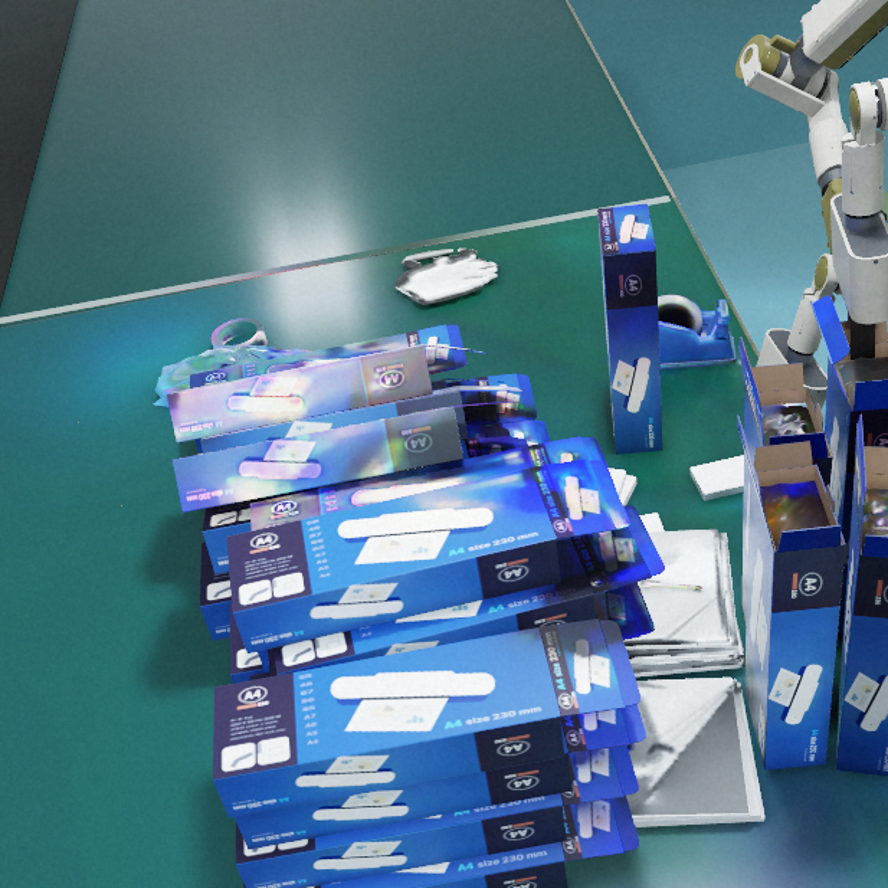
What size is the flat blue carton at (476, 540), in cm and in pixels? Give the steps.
Physical size ≈ 44.2 cm
Edges: (232, 596), (623, 507)
Apparent size = sqrt((623 - 232)^2 + (596 - 507)^2) = 401 px
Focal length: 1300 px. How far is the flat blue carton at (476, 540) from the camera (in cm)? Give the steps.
Depth = focal length * physical size / apparent size = 1300 * 44.2 / 401 = 143.3 cm
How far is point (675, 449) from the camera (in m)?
2.005
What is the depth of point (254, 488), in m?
1.629
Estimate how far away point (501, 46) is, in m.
3.237
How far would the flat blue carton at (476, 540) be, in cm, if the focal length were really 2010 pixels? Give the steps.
Depth = focal length * physical size / apparent size = 2010 * 44.2 / 401 = 221.6 cm
